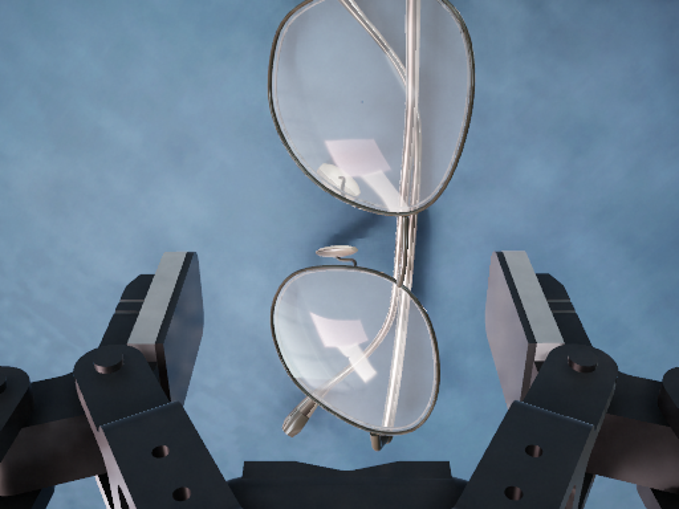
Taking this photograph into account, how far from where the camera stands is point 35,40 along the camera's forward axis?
0.189 m

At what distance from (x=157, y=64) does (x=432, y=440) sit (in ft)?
0.453

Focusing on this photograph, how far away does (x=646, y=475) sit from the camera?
138mm

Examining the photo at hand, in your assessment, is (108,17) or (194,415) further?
(194,415)

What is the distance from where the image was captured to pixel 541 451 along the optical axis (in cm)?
11.3

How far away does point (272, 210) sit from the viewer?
210 mm

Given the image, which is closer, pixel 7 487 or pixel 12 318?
pixel 7 487

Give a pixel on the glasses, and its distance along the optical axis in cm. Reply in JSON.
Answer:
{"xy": [324, 138], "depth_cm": 18.5}

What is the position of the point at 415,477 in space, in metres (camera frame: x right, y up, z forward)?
(0.011, -0.033, 0.118)

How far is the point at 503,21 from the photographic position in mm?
185

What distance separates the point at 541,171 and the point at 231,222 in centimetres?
8.1

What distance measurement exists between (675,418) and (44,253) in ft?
0.536

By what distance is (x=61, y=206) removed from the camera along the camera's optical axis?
0.210 metres

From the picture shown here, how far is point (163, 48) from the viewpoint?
0.190 m

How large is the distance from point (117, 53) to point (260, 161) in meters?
0.043

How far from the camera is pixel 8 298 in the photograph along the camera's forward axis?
225 millimetres

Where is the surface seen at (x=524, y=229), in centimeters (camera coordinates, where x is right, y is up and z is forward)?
(4.9, 0.6, 21.1)
